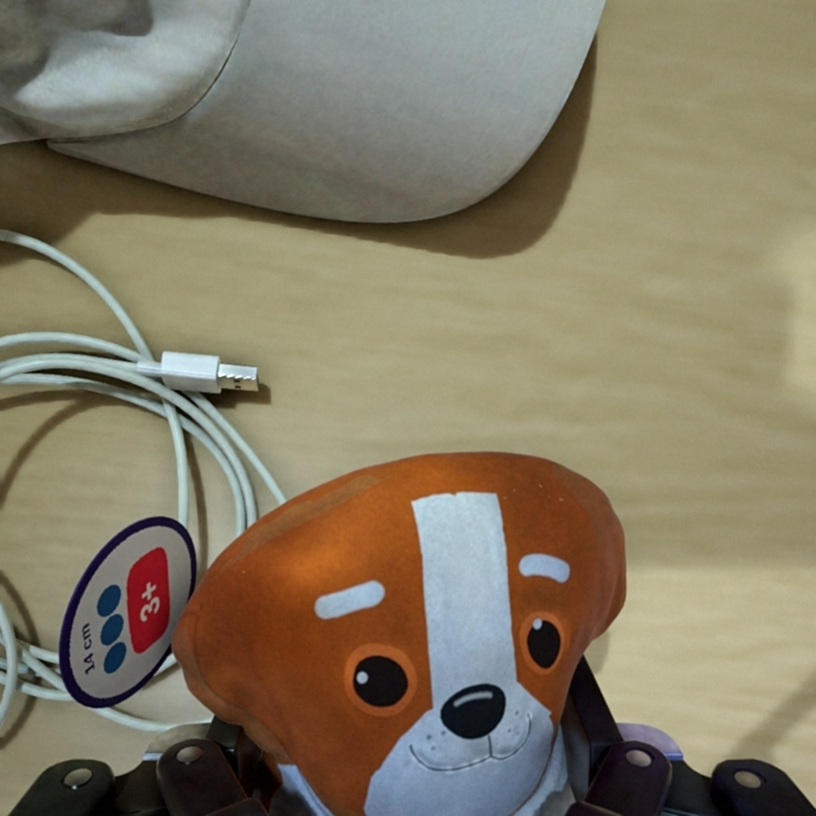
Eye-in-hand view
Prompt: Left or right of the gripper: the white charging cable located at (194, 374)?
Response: left

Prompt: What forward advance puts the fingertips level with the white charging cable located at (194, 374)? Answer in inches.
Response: about 1 inch

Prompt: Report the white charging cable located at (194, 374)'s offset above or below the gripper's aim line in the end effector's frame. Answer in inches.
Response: 3 inches up

